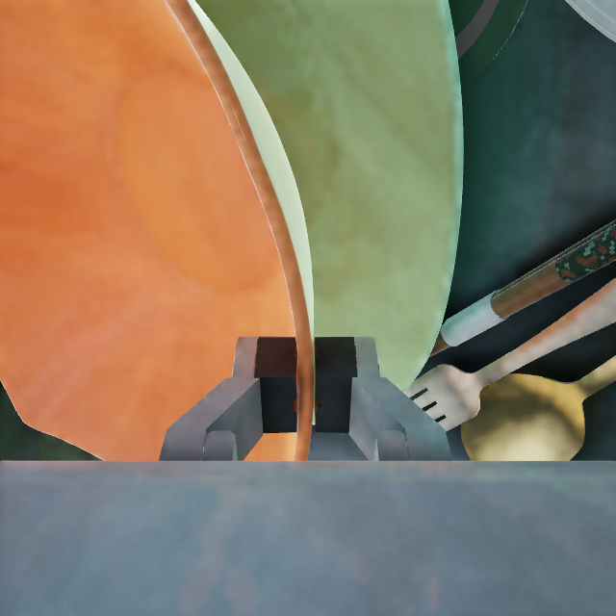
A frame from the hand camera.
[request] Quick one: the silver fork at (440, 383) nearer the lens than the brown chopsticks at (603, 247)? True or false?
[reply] False.
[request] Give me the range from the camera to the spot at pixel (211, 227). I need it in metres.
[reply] Roughly 0.224 metres.
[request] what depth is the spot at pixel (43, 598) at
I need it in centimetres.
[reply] Roughly 8.5 centimetres.
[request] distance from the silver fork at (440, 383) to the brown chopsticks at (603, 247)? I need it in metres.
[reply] Roughly 0.088 metres.
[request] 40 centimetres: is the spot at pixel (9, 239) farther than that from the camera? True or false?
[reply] False.
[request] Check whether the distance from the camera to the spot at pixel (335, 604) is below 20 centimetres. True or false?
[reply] True.
